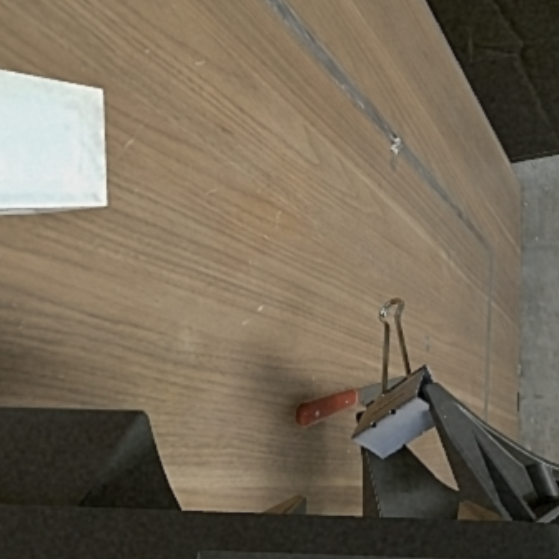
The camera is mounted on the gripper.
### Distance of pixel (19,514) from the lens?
4.7 cm.

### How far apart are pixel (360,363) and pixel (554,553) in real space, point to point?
49.3 cm.

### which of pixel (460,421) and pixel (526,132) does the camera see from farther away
Pixel (526,132).

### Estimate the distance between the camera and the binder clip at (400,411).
29.1 cm.

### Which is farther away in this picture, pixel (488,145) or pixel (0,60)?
Pixel (488,145).

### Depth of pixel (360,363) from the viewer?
52.3 cm.

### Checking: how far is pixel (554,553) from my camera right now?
3.8 cm.

